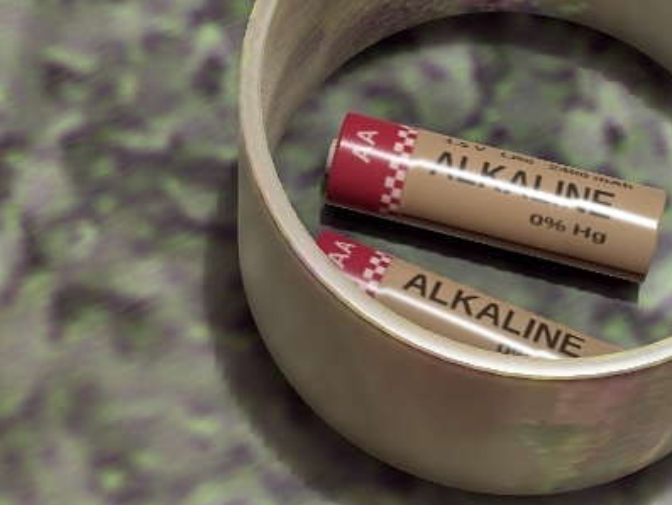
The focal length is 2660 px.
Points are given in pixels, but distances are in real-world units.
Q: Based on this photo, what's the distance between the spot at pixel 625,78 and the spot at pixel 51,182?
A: 3.5 inches.
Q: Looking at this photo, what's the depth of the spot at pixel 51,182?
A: 15.9 inches.
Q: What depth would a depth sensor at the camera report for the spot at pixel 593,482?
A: 15.2 inches.
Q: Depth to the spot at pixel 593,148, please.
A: 16.1 inches.
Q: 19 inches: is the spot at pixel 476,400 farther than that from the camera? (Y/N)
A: N.
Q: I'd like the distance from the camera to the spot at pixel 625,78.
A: 16.3 inches.
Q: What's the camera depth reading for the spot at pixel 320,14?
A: 15.3 inches.
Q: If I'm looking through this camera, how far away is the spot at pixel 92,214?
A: 15.8 inches.
